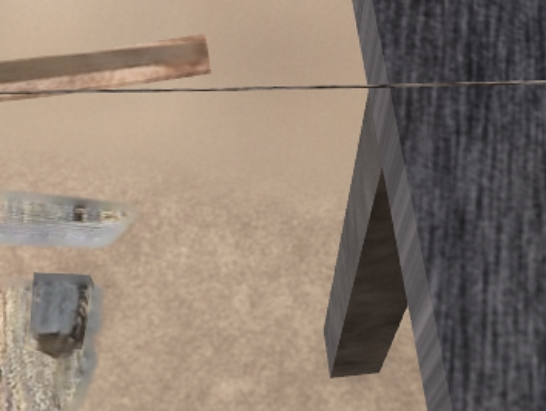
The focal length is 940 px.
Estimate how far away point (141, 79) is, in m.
0.36
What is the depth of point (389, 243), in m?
0.89
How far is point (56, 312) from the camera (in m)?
1.31
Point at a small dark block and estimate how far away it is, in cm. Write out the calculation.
Location: (60, 320)
Endpoints: (59, 350), (64, 273)
Size in the image = sqrt((64 - 59)^2 + (350 - 273)^2) = 77 px
True size: about 10.8 cm
Depth = focal length * true size / size in the image = 940 * 10.8 / 77 = 131.8 cm
